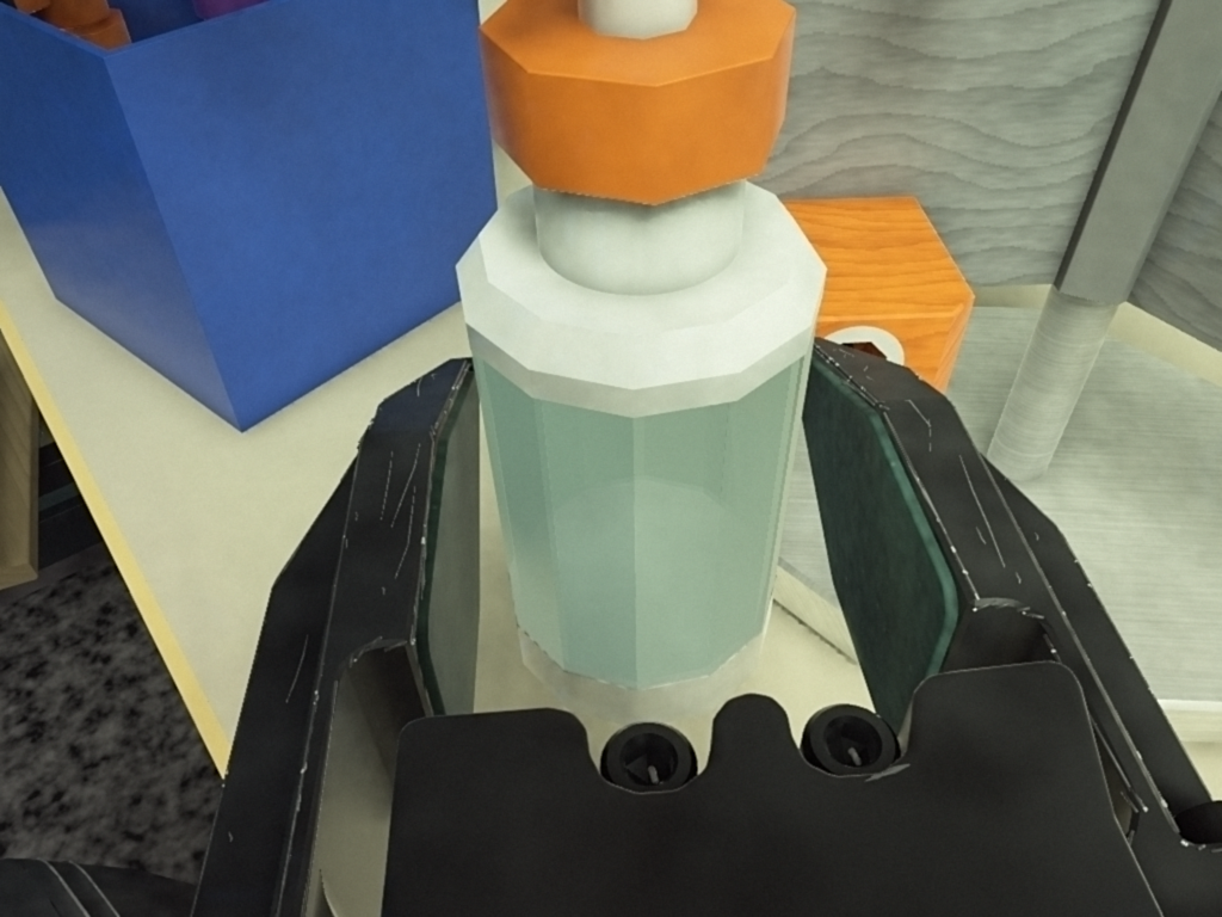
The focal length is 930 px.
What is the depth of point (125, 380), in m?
0.32
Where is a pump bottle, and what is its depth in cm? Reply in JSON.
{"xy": [618, 301], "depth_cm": 9.3}
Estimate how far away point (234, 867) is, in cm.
6.7
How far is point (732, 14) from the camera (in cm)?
8.5
